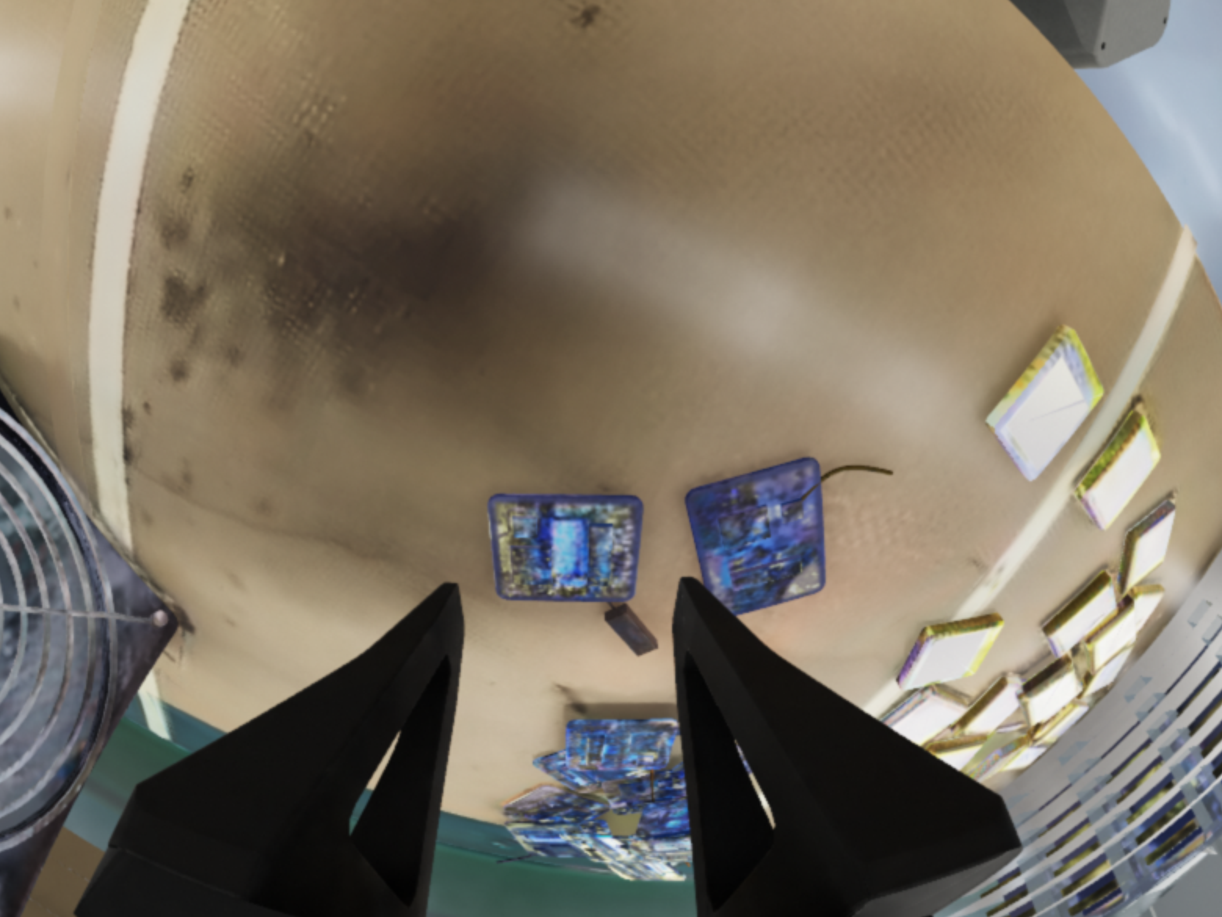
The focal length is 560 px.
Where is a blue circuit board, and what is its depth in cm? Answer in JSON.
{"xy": [588, 565], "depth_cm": 12.1}
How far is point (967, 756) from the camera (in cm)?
17.3
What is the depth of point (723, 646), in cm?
7.5
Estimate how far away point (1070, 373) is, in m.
0.094
